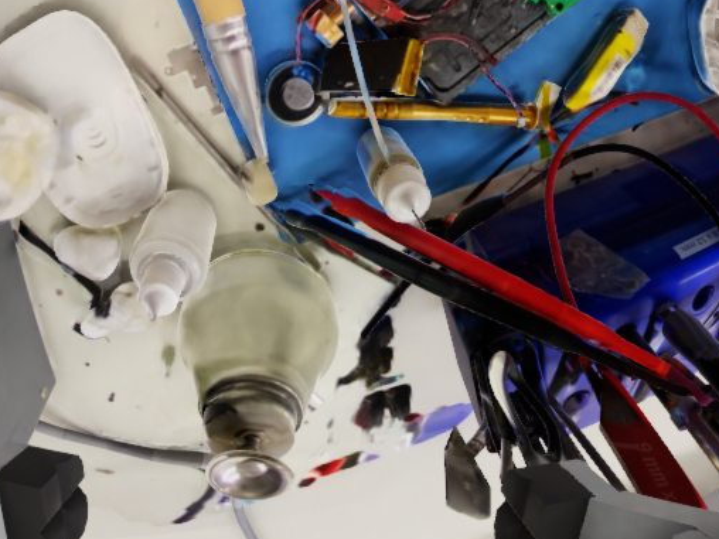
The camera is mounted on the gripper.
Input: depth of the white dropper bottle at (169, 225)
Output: approx. 7.8 inches
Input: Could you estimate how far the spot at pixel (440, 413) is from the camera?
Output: approx. 13.5 inches
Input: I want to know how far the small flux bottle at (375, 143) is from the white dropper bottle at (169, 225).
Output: approx. 3.6 inches
